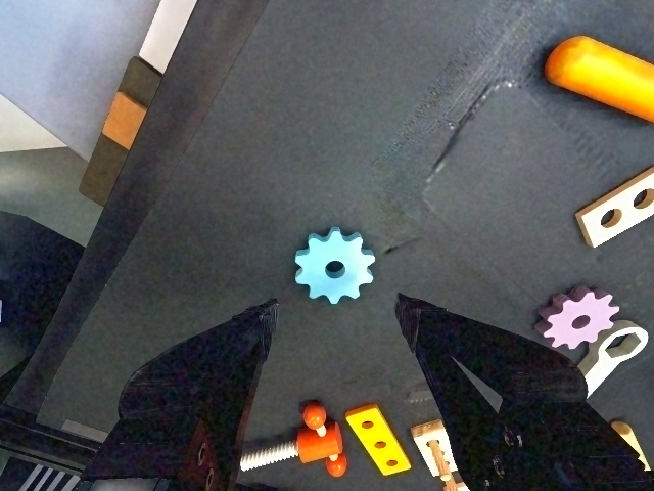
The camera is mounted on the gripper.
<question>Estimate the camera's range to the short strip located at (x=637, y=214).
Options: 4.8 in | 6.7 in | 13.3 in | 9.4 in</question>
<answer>6.7 in</answer>
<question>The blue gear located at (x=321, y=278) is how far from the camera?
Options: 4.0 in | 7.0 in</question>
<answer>7.0 in</answer>
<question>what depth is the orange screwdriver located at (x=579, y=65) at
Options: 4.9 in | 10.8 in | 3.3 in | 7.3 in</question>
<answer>4.9 in</answer>
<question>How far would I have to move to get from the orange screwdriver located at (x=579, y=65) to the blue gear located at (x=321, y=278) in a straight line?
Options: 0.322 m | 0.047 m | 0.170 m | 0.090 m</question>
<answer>0.170 m</answer>
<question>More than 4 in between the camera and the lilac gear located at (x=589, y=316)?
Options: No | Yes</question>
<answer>Yes</answer>
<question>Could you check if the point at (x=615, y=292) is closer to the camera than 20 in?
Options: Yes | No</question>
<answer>Yes</answer>
